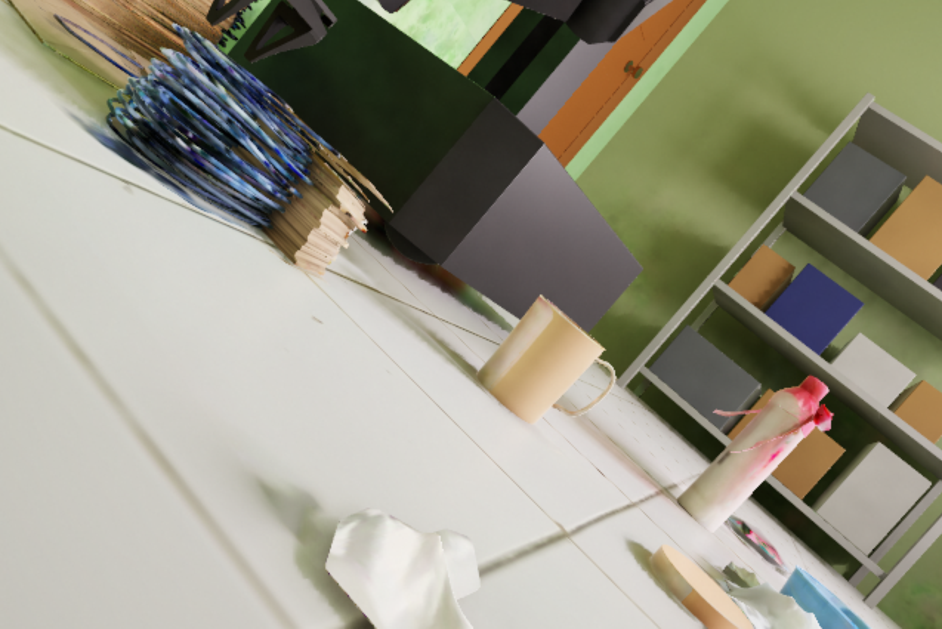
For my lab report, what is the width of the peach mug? 10.7 centimeters.
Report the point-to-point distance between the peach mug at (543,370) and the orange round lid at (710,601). 24.3 centimeters.
